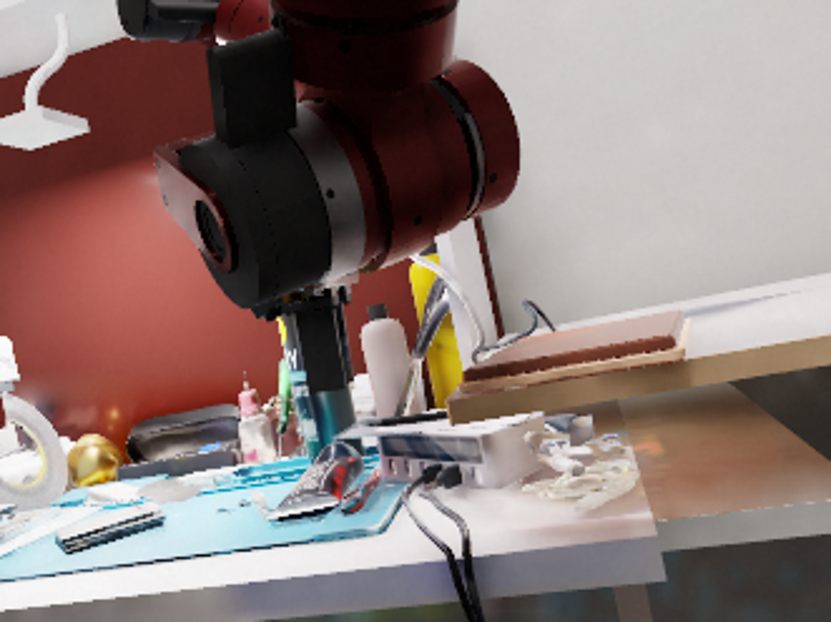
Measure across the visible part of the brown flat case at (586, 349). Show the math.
Actual size: about 13.8 cm
Opposite edges: (465, 370), (689, 332)
Apparent size = sqrt((689 - 465)^2 + (370 - 332)^2) = 227 px
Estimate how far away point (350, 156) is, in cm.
35.7
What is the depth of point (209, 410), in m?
0.978
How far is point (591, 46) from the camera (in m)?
0.922
